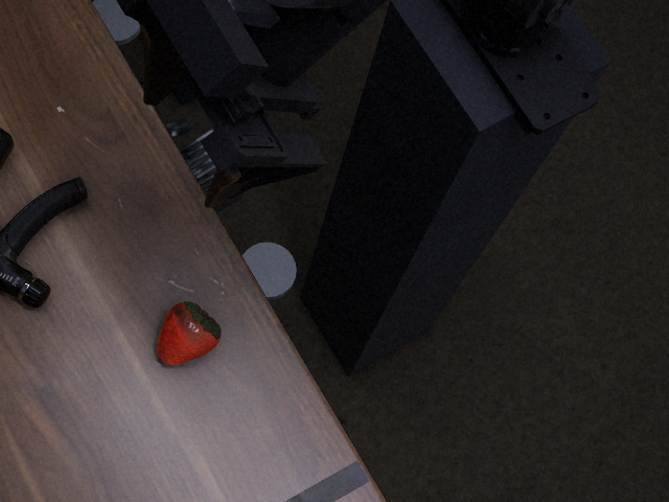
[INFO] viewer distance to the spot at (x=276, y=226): 193.8 cm.
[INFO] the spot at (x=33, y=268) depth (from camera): 97.5 cm.
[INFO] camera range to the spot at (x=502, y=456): 186.0 cm.
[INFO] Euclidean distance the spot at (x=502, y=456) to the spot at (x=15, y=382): 105.4 cm.
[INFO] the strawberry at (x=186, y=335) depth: 92.9 cm.
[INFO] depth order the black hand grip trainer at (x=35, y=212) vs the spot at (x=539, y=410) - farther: The spot at (x=539, y=410).
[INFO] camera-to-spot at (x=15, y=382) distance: 94.4 cm.
